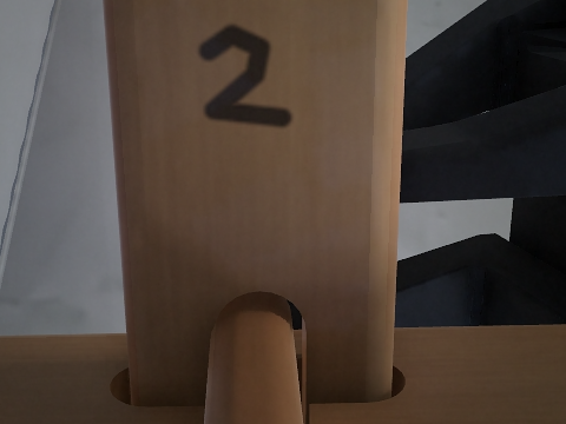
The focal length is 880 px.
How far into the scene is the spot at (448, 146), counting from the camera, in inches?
Roughly 4.6 in.
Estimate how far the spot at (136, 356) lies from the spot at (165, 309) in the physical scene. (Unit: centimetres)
Roughly 0.7 cm.
